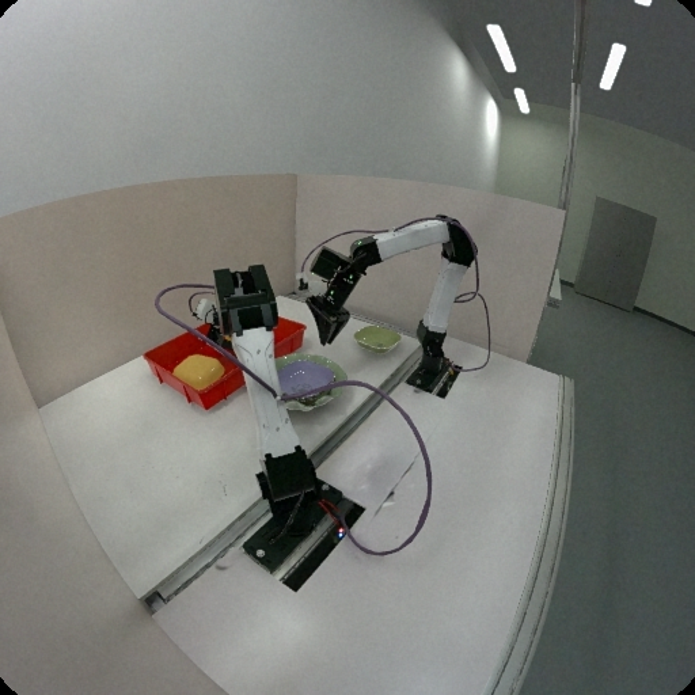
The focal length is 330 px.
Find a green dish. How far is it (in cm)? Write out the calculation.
Position in the image: (372, 334)
Endpoints: (355, 332), (396, 345)
Apparent size = √((396 − 355)² + (345 − 332)²) = 43 px
Physical size ≈ 14.8 cm
Depth = focal length × physical size / apparent size = 330 × 14.8 / 43 = 113.6 cm
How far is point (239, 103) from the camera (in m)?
1.00
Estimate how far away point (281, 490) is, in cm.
43.5
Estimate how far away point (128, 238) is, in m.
0.79
